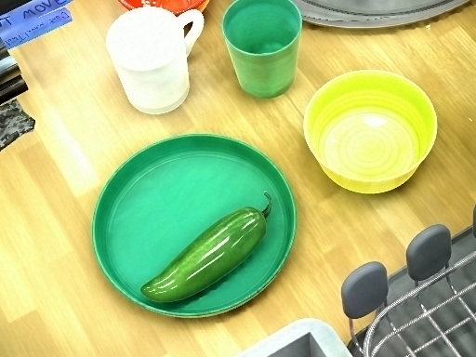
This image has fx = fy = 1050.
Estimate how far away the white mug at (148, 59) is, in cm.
103.0
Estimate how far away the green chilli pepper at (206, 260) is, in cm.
94.6
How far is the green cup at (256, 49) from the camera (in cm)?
99.1
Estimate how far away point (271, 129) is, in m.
1.008
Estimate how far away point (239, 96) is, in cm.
103.1
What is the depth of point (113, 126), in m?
1.025
